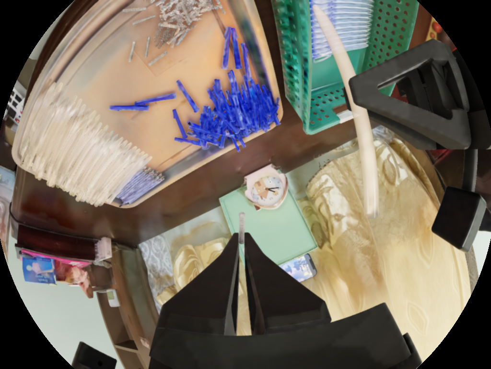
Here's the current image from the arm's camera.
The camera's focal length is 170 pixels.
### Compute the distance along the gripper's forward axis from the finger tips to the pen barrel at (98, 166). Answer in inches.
4.1

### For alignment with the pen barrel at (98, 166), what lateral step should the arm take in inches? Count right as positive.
-8.4

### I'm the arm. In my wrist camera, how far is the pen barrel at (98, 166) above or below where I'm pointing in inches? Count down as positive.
-1.0

